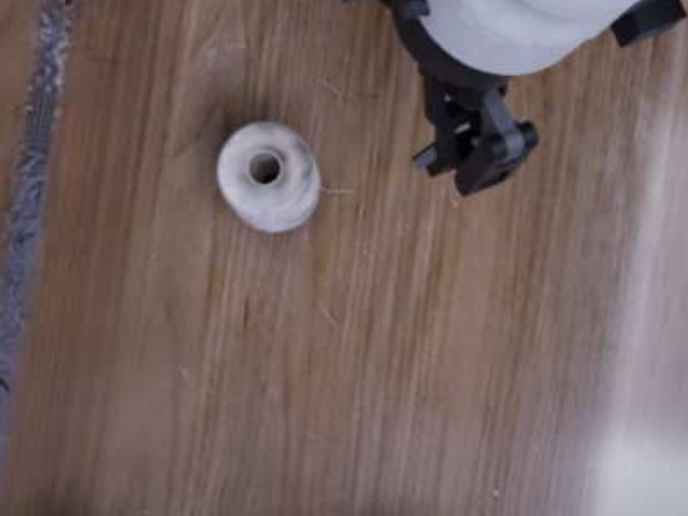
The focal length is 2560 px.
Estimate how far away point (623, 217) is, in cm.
147.6
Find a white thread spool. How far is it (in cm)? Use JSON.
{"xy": [248, 167], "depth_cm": 138.1}
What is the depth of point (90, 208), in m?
1.48
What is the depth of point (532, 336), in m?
1.47
